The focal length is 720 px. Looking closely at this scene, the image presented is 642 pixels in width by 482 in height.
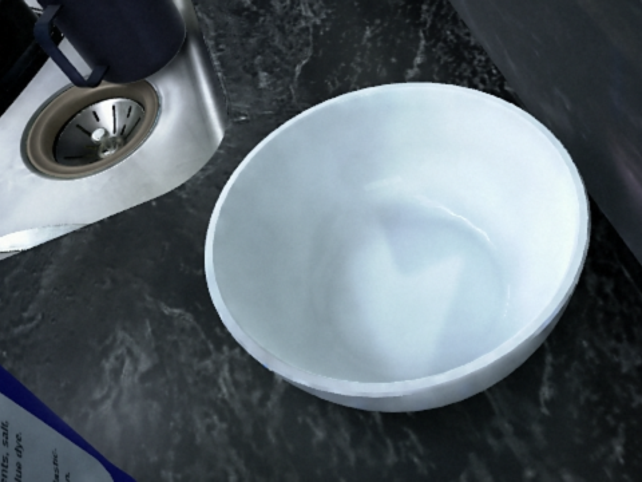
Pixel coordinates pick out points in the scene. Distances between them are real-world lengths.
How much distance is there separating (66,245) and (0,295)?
3.3 centimetres

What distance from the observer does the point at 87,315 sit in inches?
11.64

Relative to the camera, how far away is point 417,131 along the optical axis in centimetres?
26.2

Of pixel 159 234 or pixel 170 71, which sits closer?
pixel 159 234

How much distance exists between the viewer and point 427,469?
0.226m

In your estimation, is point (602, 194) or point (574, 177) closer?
point (574, 177)

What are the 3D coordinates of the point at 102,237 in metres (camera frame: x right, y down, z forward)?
(-0.094, -0.001, 0.318)

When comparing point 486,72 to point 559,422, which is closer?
point 559,422

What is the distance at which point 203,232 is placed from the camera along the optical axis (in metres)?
0.306

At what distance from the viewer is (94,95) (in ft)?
2.090

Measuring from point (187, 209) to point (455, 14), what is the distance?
159mm

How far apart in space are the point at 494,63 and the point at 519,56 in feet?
0.123

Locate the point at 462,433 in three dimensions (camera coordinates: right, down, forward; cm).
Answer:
(4.5, 6.2, 23.0)

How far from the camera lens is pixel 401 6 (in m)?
0.359

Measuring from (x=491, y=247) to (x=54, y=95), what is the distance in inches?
19.55

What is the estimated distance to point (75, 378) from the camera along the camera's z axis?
279 millimetres

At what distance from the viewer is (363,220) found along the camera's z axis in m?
0.276
